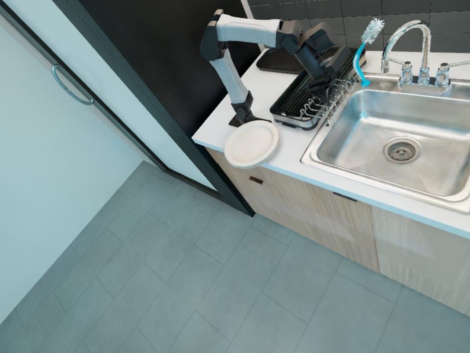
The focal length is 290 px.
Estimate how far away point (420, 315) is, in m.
1.300
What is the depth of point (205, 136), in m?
1.280
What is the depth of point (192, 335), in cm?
165.7
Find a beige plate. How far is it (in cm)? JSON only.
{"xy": [259, 133], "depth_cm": 112.4}
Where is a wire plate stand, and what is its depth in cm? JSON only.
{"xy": [331, 101], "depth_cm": 91.3}
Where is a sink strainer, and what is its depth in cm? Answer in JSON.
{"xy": [399, 152], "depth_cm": 101.5}
